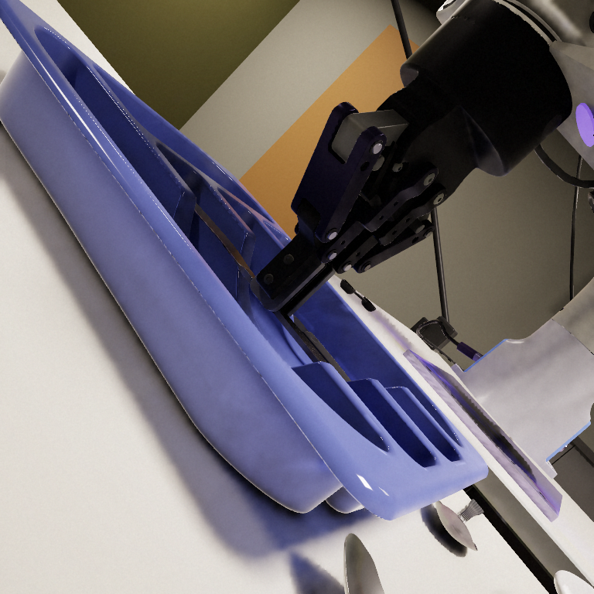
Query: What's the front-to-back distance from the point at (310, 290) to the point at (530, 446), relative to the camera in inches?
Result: 16.3in
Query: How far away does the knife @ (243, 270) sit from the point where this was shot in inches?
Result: 12.4in
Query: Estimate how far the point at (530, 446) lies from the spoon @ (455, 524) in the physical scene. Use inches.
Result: 16.3in
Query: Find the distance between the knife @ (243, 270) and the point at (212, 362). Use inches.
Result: 4.2in
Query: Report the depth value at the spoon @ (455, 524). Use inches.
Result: 14.0in
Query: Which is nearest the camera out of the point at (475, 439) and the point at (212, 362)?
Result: the point at (212, 362)
